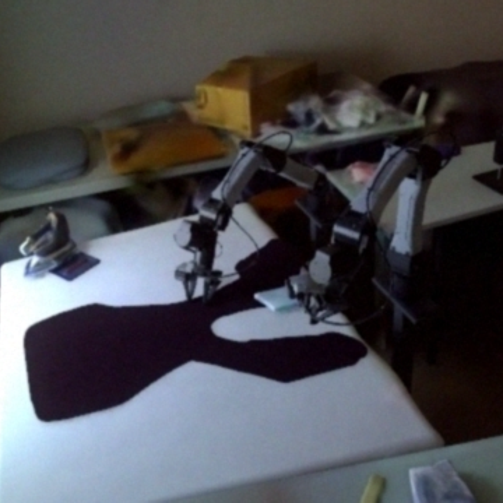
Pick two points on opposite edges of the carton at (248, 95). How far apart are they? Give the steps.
True span ≈ 57.0 cm
Edge pixels: (197, 98), (318, 91)
Apparent span = √((318 − 197)² + (98 − 91)²) = 121 px
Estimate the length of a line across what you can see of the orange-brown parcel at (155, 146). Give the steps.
True span ≈ 49.1 cm
Edge pixels: (106, 153), (217, 139)
Apparent span = √((217 − 106)² + (153 − 139)²) = 112 px
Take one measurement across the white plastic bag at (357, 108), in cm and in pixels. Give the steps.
True span ≈ 32.1 cm
Edge pixels: (313, 108), (386, 108)
Apparent span = 386 − 313 = 73 px
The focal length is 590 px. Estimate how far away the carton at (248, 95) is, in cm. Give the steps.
Distance from the camera = focal length × true span / apparent span = 590 × 57.0 / 121 = 277.9 cm
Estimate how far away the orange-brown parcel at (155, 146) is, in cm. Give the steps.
Distance from the camera = focal length × true span / apparent span = 590 × 49.1 / 112 = 258.7 cm
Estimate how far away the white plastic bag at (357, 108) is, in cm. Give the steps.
Distance from the camera = focal length × true span / apparent span = 590 × 32.1 / 73 = 259.4 cm
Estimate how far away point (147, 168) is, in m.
2.466
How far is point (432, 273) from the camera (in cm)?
307.2
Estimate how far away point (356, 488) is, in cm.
112.8
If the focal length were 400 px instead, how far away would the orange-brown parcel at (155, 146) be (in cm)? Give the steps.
Distance from the camera = focal length × true span / apparent span = 400 × 49.1 / 112 = 175.4 cm
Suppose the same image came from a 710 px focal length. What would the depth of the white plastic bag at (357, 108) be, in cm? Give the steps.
Distance from the camera = focal length × true span / apparent span = 710 × 32.1 / 73 = 312.2 cm
